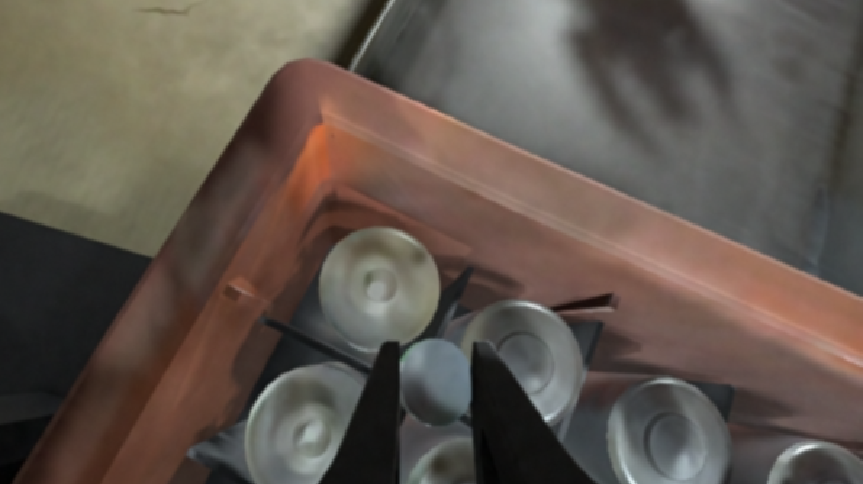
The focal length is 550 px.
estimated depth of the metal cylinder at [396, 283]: 15.1 centimeters
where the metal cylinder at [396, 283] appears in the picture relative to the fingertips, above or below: above
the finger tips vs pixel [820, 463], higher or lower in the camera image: higher
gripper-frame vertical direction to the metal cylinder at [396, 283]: down
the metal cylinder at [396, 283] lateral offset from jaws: 0.8 centimeters left
